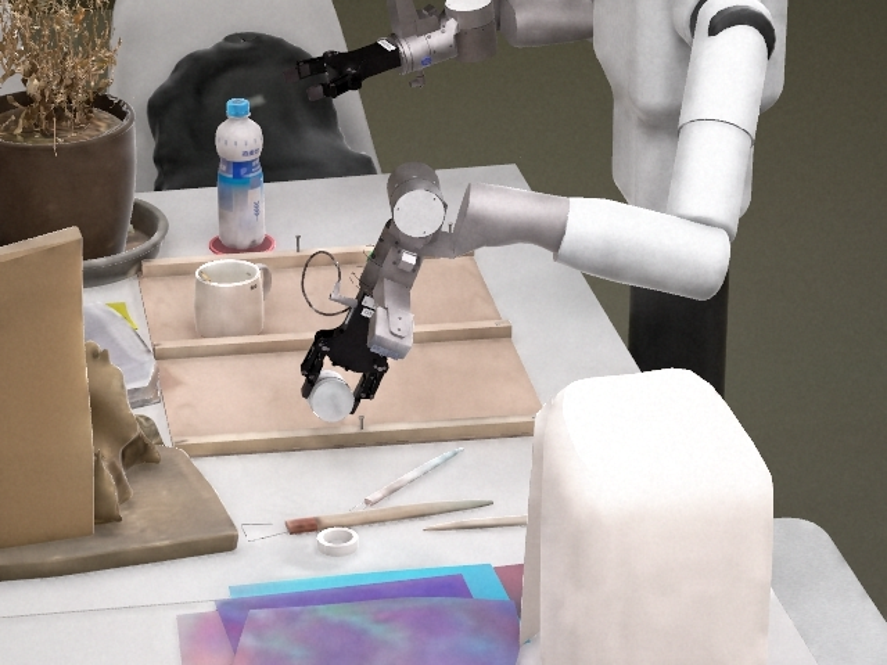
Looking at the picture, what's the actual width of the plastic drink bottle at (243, 201), in feet? Reply in plain English.
Answer: Around 0.2 ft, I'd say.
How long is it, the plastic drink bottle at (243, 201), in feet? Reply in plain English.
Answer: close to 0.6 ft
Say how far the plant pot at (67, 160) is from the plastic drink bottle at (243, 201). Report lengths in feet. Reply in plain English.
Answer: Straight line: 0.9 ft.
